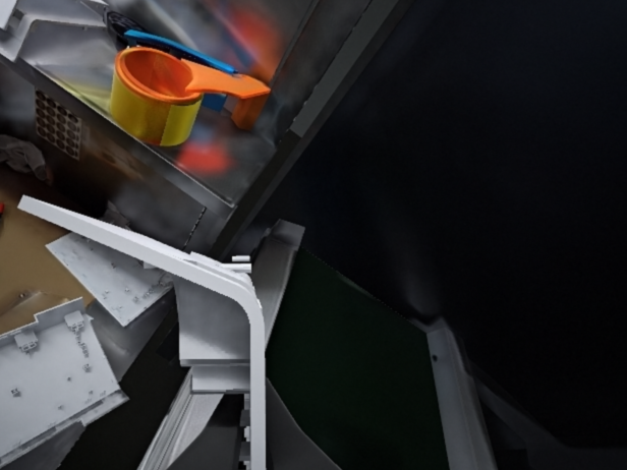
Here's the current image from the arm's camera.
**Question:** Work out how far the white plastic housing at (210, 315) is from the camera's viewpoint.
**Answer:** 5.7 centimeters

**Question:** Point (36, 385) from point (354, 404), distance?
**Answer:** 45.6 centimeters

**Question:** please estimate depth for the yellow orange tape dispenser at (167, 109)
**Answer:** 29.0 centimeters

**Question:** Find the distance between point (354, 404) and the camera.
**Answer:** 47.0 centimeters

